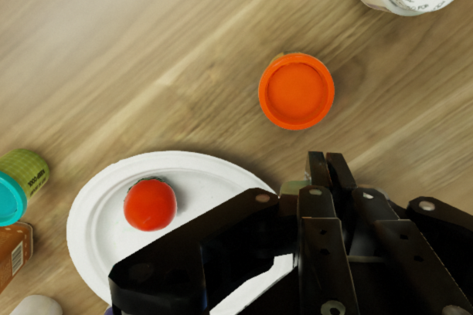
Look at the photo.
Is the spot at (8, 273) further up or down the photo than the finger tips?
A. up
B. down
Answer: B. down
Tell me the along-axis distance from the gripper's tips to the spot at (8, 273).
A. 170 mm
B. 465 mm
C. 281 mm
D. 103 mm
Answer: D. 103 mm
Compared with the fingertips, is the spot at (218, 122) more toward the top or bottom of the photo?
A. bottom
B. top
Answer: B. top
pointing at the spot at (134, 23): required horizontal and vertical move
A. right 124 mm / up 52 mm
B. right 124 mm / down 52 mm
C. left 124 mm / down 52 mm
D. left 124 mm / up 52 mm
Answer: D. left 124 mm / up 52 mm
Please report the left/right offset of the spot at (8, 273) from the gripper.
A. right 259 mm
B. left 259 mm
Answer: B. left 259 mm
